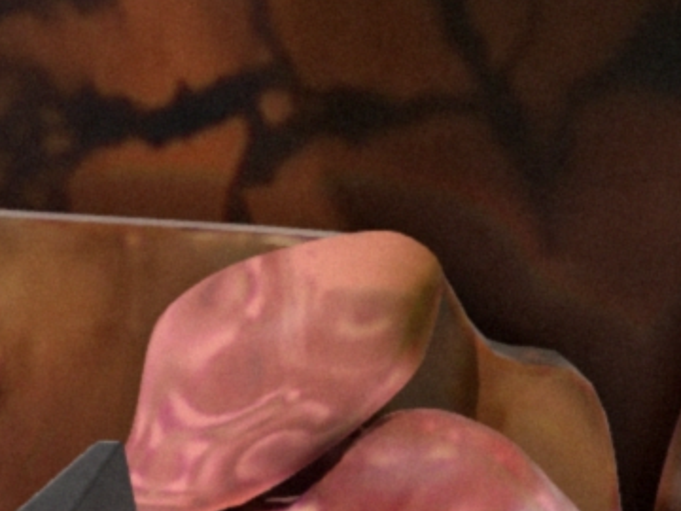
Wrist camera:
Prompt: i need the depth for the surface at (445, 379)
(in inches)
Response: I'd estimate 7.1 inches.

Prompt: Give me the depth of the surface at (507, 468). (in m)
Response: Close to 0.157 meters.

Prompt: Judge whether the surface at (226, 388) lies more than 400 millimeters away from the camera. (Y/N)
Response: N.

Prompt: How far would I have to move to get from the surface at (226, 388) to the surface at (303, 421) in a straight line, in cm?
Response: 1.3 centimeters

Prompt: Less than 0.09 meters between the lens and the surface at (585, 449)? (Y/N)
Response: N.

